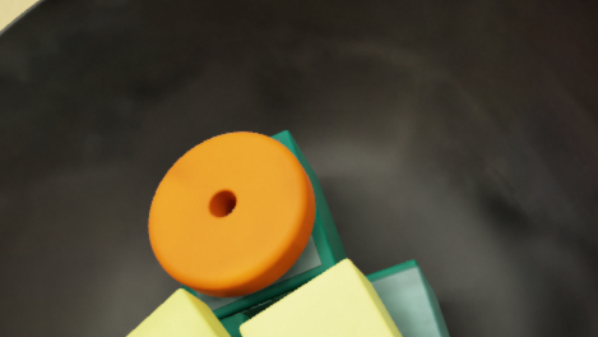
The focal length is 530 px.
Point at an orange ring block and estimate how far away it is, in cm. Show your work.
Location: (180, 234)
Edge pixels: (171, 276), (293, 154)
Size in pixels = √((293 - 171)² + (276 - 154)²) = 173 px
Actual size ≈ 3.8 cm
Depth = focal length × actual size / size in pixels = 530 × 3.8 / 173 = 11.6 cm
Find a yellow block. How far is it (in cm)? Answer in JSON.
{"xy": [329, 331], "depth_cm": 9.4}
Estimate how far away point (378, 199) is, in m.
0.15
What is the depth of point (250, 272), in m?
0.11
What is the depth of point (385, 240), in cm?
14.5
